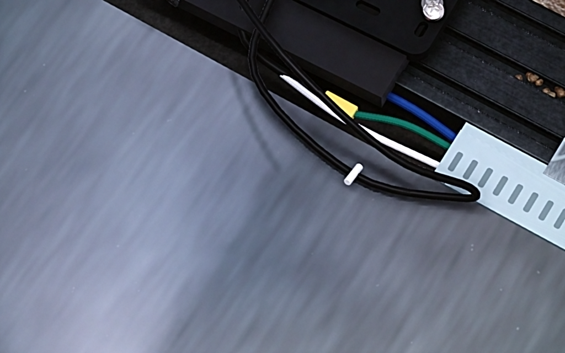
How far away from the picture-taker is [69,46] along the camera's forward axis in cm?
106.7

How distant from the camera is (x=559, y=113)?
3.383ft

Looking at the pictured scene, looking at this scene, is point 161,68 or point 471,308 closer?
point 471,308

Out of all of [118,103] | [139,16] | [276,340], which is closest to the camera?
[276,340]

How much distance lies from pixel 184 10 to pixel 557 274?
0.925 ft

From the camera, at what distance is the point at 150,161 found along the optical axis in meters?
1.033

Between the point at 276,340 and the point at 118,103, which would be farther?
the point at 118,103

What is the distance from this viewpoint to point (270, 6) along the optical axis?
1.047m

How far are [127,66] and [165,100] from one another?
0.110 feet

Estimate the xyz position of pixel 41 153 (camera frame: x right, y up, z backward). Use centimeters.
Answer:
(-14.4, 1.4, -103.7)

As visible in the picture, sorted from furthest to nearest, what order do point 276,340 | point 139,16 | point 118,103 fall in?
point 139,16, point 118,103, point 276,340

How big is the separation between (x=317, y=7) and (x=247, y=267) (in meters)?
0.166

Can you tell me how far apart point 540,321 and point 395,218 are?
104 mm

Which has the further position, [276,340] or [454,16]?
[454,16]

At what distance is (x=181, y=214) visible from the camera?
101.8 centimetres

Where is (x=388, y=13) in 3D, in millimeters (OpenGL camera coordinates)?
(64, 98, -1044)

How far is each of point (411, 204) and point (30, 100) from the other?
240mm

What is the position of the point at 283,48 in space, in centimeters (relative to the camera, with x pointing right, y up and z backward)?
(0.1, 7.7, -104.5)

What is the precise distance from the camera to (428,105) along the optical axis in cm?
104.5

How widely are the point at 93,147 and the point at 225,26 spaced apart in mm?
111

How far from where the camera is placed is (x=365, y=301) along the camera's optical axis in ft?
3.255

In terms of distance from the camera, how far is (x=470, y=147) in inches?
40.36

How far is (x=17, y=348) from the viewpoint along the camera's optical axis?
0.988 metres
